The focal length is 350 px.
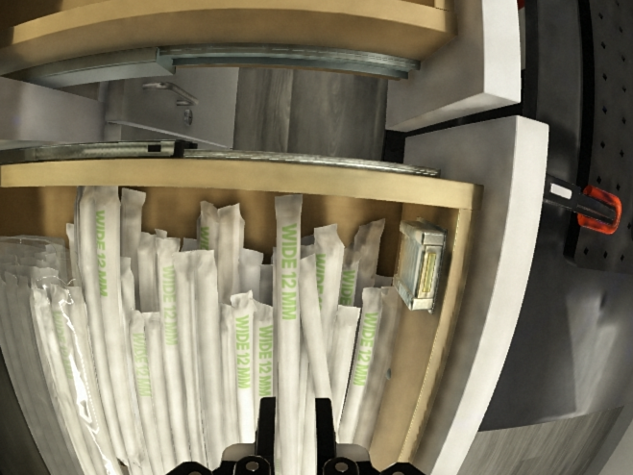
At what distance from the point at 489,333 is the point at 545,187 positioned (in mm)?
82

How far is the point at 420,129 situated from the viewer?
0.628 meters

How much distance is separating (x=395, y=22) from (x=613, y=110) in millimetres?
185

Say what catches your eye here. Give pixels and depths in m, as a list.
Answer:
- wrapped straw (286, 370): 0.204 m

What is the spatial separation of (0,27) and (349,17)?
1.030ft

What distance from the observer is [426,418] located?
0.173 metres

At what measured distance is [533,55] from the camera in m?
0.182

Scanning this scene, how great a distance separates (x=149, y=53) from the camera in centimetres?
16.0

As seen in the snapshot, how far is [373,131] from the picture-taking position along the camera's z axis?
0.906m

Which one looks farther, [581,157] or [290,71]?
[290,71]

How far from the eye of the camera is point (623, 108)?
0.174 metres

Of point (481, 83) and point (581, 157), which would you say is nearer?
point (481, 83)

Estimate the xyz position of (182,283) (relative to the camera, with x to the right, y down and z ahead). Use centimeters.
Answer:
(-8.2, 2.8, 20.0)

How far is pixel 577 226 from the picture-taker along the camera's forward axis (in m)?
0.194

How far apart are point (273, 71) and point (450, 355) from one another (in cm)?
88.0

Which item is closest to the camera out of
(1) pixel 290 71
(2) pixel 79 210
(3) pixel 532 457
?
(2) pixel 79 210

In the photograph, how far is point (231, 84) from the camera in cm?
69.0

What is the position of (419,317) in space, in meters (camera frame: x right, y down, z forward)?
(0.058, 0.044, 0.184)
